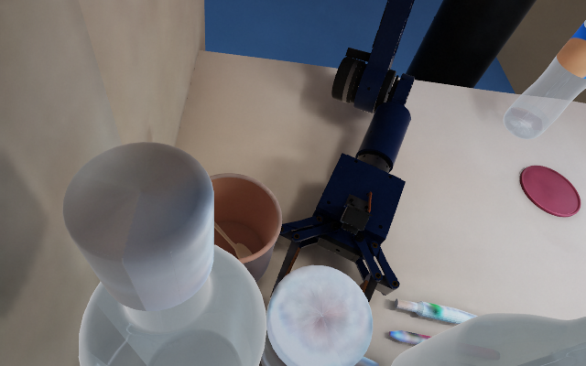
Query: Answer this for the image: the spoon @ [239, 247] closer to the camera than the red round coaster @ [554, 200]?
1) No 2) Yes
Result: 2
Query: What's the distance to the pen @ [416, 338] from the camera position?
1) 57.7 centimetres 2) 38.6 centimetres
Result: 2
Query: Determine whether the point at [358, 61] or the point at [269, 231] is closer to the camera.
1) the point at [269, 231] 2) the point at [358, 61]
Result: 1
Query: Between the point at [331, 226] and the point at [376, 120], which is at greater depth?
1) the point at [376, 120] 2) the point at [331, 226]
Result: 1
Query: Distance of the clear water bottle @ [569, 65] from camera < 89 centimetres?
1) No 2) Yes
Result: 2
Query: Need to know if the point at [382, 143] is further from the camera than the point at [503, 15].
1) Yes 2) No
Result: 2
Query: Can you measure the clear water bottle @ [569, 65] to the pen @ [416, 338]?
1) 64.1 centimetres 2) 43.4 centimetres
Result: 2
